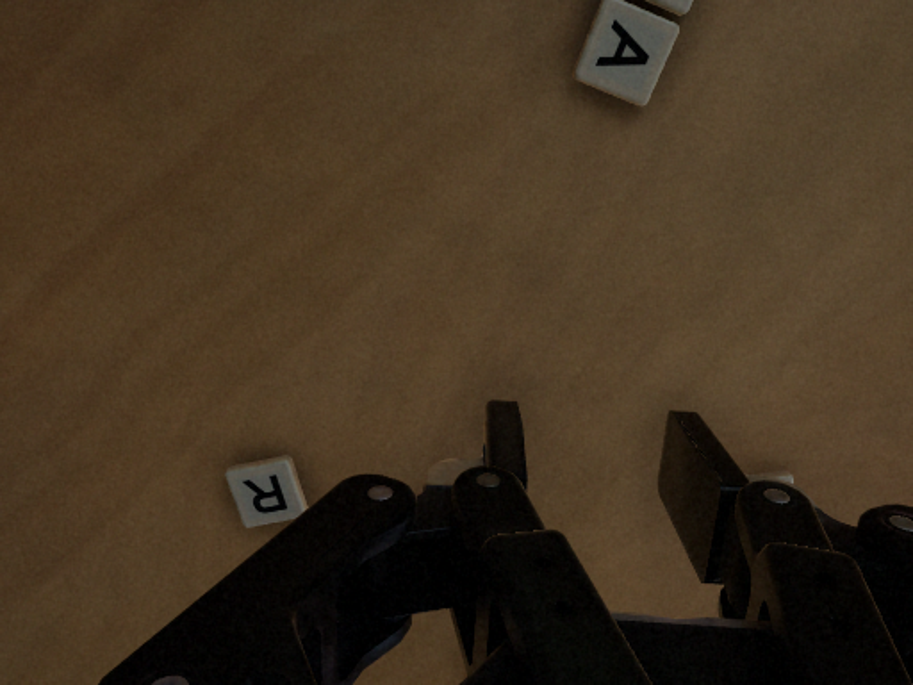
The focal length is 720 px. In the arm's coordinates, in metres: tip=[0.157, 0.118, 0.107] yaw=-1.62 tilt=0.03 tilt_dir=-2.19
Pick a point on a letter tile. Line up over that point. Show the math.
Letter tile: pixel (625, 40)
Where the gripper would land: (570, 397)
Offset right in the image ≈ 0.004 m
Offset up in the image ≈ 0.090 m
Image right, in the arm's axes = (cos(yaw), sin(yaw)) = (cos(-1.62), sin(-1.62)) = (-0.049, -0.999)
Image up, in the arm's axes = (-sin(yaw), cos(yaw)) = (0.999, -0.049)
Move = offset right · image right + offset up · image up = 0.004 · (-0.049, -0.999) + 0.090 · (0.999, -0.049) = (0.090, -0.008) m
Target = tip + move = (0.157, 0.118) + (0.090, -0.008) = (0.247, 0.110) m
Length of the move = √(0.090² + (-0.008)²) = 0.090 m
Lined up before the move (within 0.02 m)? 0.090 ≥ 0.02, so no
